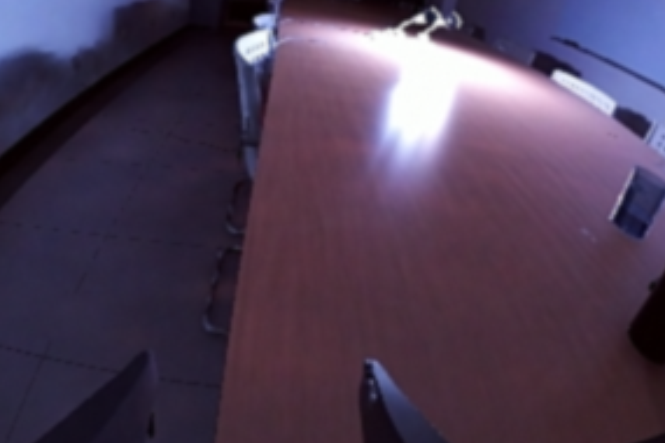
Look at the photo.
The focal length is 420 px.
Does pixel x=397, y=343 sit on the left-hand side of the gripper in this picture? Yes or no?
no

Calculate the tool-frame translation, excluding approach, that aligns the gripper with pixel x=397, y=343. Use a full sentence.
Aligning the claw with pixel x=397, y=343 in the tool frame takes 3.6 inches right and 5.3 inches down.

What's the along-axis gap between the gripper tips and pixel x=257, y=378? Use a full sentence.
To be level with pixel x=257, y=378, the gripper must still advance 4.7 inches.

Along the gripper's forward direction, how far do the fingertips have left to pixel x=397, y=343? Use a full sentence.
Only counting the approach direction, pixel x=397, y=343 is forward of the fingertip plane by 6.3 inches.

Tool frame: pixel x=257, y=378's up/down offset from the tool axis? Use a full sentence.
In the tool frame, the up-or-down offset from the tool line to pixel x=257, y=378 is 5.1 inches down.

